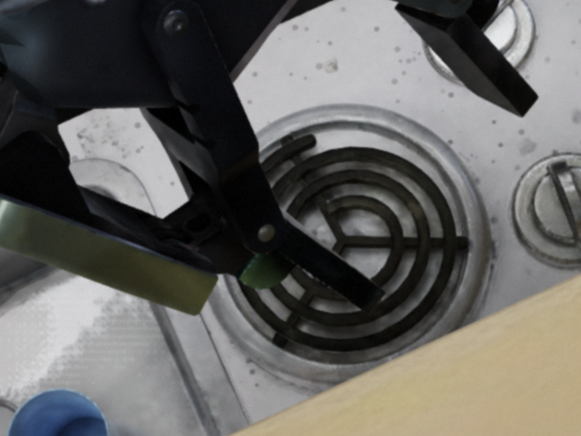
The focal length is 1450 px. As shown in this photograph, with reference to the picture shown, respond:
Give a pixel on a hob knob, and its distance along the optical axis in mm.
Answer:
[557,197], 655 mm

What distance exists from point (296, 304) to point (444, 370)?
41.5 centimetres

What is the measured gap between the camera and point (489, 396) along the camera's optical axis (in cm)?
23.3

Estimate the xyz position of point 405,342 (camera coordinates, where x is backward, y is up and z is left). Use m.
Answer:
(-0.652, -0.056, -0.052)

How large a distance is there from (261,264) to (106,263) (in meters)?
0.04

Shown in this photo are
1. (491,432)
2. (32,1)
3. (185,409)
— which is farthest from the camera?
(185,409)

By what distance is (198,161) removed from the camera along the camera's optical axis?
306 millimetres

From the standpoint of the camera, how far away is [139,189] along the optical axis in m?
0.69

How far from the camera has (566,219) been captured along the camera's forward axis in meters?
0.65

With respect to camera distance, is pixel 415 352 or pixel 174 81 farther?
pixel 174 81

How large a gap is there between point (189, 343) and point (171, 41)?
0.40 m

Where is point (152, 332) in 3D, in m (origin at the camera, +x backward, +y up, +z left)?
(-0.737, -0.058, 0.070)

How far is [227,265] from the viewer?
320 mm

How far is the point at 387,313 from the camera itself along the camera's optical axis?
2.122ft

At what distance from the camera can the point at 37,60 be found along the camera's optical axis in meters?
0.28

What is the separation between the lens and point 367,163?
0.67 m

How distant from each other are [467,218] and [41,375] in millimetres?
236

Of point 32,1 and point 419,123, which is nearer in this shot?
point 32,1
